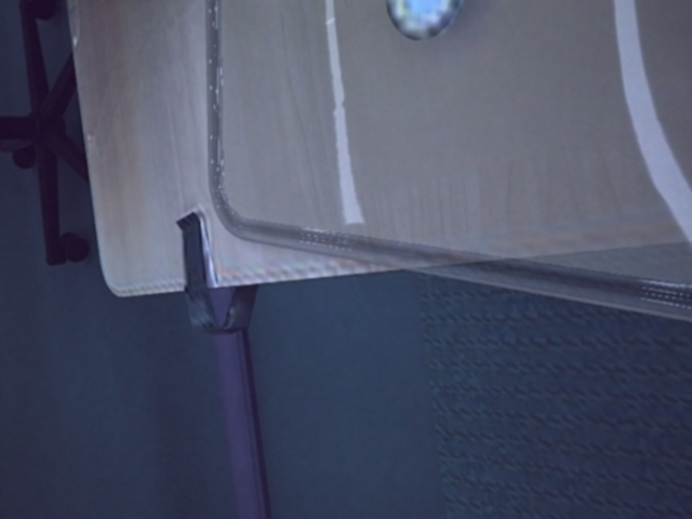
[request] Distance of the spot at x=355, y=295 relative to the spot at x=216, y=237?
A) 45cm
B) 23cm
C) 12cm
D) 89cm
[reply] D
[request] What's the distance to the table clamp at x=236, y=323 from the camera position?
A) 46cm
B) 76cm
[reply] A
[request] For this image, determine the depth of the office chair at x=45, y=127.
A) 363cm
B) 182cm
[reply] B
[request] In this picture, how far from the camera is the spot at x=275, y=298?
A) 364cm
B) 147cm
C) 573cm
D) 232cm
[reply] B
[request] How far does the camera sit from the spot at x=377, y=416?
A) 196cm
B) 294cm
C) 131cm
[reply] C
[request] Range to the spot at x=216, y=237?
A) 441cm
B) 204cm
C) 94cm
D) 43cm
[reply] D
